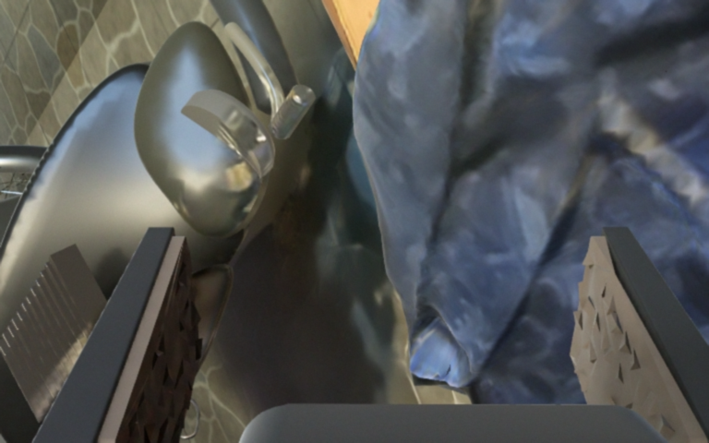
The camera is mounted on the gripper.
fingertip-to-surface at (706,3) lateral offset (cm; count right as positive): 7
the surface at (706,3) vertical alignment error from the gripper axis, hand camera (cm; use signs: + is down): -3
fingertips to the surface at (621,212) (cm): 11
forward gap from the jaw tips along the gripper's axis to the surface at (392,141) (cm): 11
